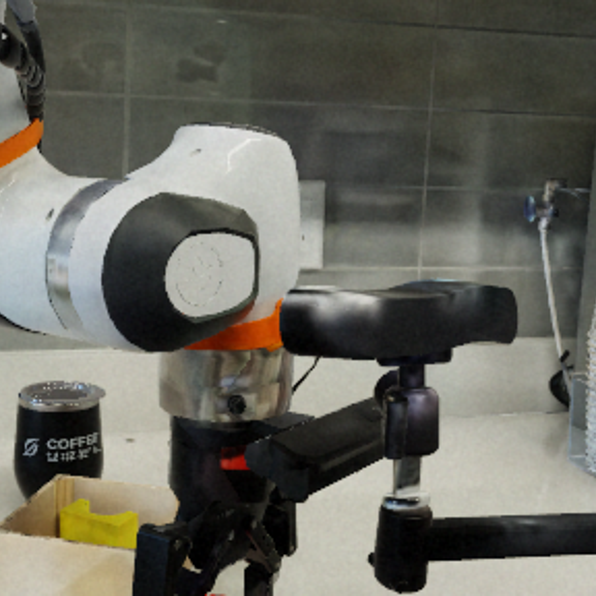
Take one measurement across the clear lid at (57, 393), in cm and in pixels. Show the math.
Actual size ≈ 8.1 cm
Edges: (20, 393), (105, 393)
Apparent size = 105 − 20 = 85 px
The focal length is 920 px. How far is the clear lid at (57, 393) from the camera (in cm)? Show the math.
Distance = focal length × actual size ÷ apparent size = 920 × 8.1 ÷ 85 = 87.7 cm
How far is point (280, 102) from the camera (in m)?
1.152
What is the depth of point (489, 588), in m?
0.772
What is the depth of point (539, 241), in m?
1.277
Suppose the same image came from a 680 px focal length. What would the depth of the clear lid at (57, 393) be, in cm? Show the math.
Distance = focal length × actual size ÷ apparent size = 680 × 8.1 ÷ 85 = 64.8 cm
